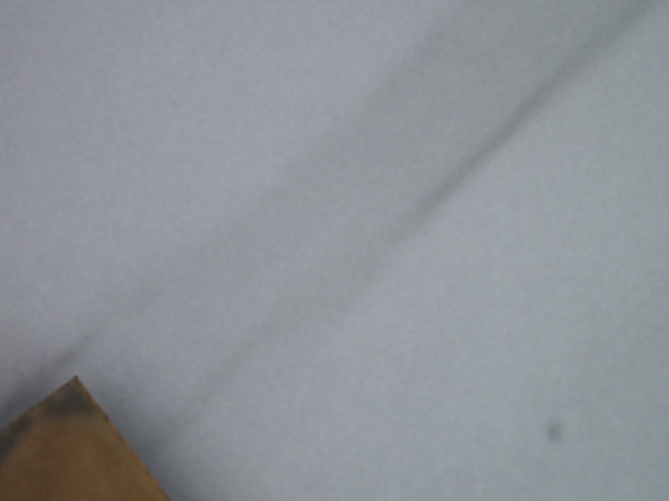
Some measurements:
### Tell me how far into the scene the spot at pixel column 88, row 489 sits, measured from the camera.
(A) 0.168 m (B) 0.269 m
(A)

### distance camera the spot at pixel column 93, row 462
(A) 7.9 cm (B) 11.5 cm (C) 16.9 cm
(C)

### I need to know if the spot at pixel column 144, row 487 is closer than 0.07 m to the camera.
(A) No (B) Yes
(A)

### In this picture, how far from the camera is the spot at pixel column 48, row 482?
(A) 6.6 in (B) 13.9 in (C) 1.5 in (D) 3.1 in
(A)

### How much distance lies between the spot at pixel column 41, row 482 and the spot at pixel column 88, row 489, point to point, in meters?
0.006 m

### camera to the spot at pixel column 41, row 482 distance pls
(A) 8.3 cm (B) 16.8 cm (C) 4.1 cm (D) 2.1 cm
(B)

